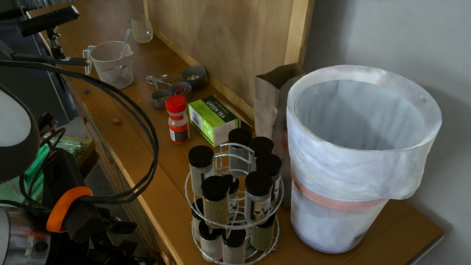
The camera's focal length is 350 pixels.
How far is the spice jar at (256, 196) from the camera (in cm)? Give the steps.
Physical size ≈ 4.3 cm
Edges: (244, 196), (270, 197)
Size in pixels = √((270 − 244)² + (197 − 196)²) = 26 px
Depth = focal length × physical size ÷ size in pixels = 350 × 4.3 ÷ 26 = 57.9 cm
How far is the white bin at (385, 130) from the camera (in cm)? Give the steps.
Physical size ≈ 30.2 cm
Edges: (362, 65), (368, 228)
Size in pixels = √((368 − 362)² + (228 − 65)²) = 163 px
Depth = focal length × physical size ÷ size in pixels = 350 × 30.2 ÷ 163 = 64.8 cm
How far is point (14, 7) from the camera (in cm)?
187.6
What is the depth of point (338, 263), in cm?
70.7
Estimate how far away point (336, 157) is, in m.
0.50
